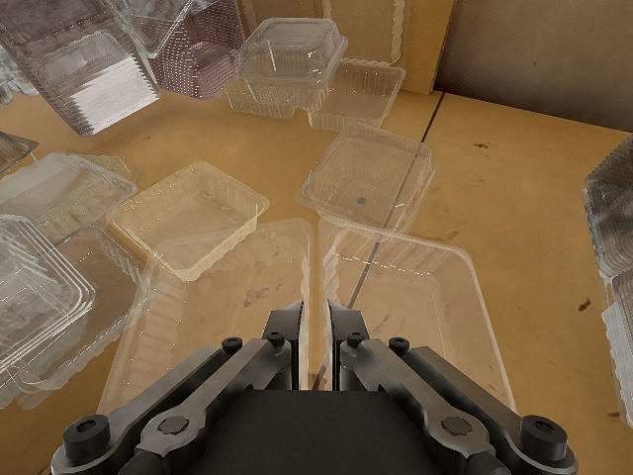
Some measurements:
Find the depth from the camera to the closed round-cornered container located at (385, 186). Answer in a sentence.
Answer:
Measured from the camera, the closed round-cornered container located at (385, 186) is 0.250m away.
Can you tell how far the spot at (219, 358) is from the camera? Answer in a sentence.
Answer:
From the viewpoint of this photo, the spot at (219, 358) is 0.086m away.
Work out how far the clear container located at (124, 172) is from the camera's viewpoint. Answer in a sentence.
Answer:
Measured from the camera, the clear container located at (124, 172) is 0.335m away.
